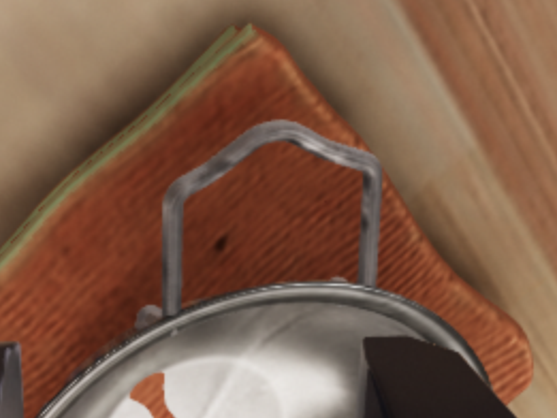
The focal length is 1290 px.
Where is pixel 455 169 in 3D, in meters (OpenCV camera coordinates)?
(0.034, -0.008, 0.257)

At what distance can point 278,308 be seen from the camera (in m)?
0.230

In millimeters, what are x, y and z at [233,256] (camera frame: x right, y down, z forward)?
(-8, 9, 232)

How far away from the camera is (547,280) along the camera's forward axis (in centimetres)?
28.0

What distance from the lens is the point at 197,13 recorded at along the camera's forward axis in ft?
0.718

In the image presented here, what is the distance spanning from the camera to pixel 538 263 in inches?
10.91

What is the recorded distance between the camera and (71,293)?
0.717 ft

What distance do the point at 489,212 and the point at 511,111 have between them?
0.070ft

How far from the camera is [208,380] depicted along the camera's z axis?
0.787ft

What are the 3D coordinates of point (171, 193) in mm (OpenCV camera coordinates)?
(-15, -2, 187)

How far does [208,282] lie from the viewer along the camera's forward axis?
23.1 centimetres

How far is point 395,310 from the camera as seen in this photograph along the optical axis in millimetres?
212

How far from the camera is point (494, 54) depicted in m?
0.248
